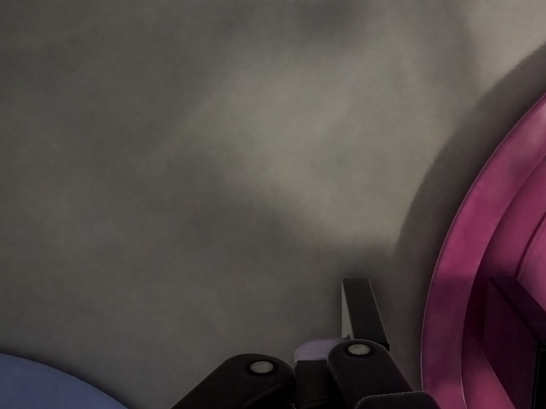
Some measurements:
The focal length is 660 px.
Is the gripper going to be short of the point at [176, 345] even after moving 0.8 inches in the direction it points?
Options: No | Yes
No
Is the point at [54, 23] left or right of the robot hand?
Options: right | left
left
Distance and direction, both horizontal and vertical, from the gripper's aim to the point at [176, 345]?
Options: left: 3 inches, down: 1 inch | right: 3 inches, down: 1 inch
left: 3 inches, down: 1 inch
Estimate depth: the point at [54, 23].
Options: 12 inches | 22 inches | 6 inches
6 inches
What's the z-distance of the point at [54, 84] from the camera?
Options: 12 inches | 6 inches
6 inches
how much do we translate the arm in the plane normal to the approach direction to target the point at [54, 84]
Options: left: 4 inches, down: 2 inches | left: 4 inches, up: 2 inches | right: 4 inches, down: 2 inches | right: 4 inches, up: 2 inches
left: 4 inches, up: 2 inches
